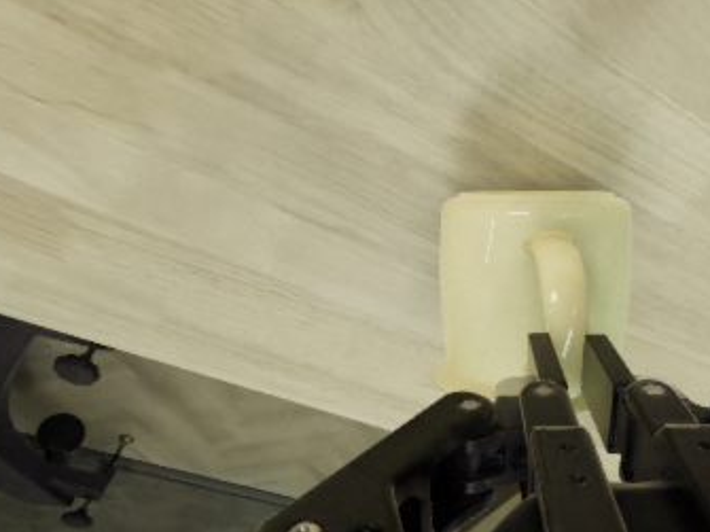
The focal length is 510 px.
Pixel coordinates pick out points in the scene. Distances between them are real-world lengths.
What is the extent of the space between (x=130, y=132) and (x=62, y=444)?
1746 mm

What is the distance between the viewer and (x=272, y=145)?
0.28 meters

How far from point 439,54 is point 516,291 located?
112 millimetres

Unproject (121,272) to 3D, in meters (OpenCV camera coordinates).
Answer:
(-0.129, 0.008, 0.354)

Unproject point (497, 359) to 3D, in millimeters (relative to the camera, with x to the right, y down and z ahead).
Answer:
(61, 39, 199)

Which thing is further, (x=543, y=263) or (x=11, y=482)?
(x=11, y=482)

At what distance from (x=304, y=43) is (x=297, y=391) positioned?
25.3 centimetres

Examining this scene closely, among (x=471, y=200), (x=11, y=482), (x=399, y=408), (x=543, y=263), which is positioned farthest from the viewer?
(x=11, y=482)

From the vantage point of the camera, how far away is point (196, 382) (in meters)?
1.62

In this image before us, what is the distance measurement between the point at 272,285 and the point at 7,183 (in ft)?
0.45

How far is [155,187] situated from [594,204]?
0.744 ft

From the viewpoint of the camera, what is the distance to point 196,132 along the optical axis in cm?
28.1

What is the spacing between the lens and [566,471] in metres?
0.08

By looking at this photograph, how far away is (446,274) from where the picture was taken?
0.22 m

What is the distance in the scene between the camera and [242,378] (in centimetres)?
40.6

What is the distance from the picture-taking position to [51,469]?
1.68 meters

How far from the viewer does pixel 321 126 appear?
26.4 centimetres

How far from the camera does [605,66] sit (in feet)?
0.70

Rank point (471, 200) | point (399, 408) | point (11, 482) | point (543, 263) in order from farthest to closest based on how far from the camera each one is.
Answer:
1. point (11, 482)
2. point (399, 408)
3. point (471, 200)
4. point (543, 263)

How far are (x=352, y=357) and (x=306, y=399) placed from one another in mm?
68

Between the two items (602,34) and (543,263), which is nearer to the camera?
(543,263)

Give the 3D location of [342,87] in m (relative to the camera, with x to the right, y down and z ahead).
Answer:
(0.000, -0.079, 0.250)
